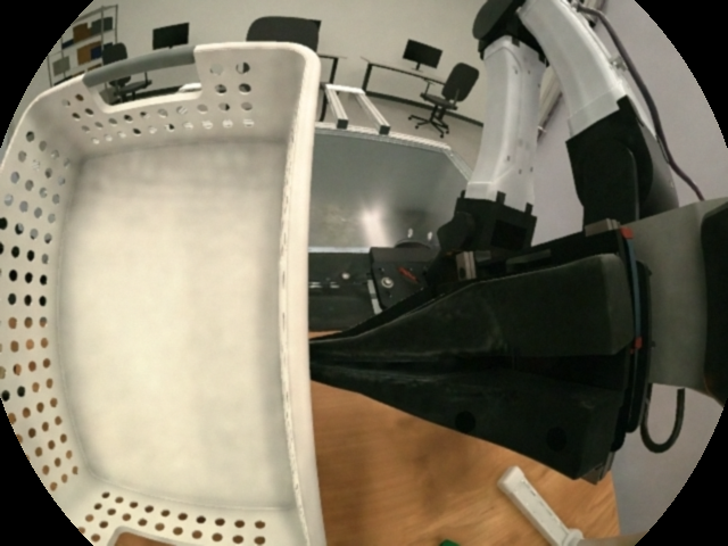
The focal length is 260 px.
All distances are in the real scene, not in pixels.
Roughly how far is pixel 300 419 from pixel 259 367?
3.21 inches

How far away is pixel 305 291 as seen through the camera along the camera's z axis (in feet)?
0.275

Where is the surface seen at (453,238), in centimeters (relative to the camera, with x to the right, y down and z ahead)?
(8.9, -3.5, 25.4)

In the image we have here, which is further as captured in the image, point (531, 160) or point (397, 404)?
point (531, 160)

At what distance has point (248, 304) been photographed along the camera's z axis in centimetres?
14.9

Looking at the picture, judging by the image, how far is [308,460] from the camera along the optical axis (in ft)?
0.249

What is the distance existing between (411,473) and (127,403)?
255mm

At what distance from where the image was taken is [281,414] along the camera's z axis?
0.146 m

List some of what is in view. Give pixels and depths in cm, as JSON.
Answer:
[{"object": "white plastic basket", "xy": [189, 261], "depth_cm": 14.1}]

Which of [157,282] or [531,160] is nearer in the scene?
[157,282]

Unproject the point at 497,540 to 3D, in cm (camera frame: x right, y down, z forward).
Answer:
(14.9, 29.9, 15.8)

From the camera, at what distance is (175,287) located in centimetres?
13.6

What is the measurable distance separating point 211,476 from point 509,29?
0.473 m

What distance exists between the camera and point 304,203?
0.086 m

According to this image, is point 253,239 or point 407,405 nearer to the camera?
point 407,405

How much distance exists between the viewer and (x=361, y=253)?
14.75 inches

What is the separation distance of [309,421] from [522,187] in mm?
257

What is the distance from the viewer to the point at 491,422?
6.0 cm
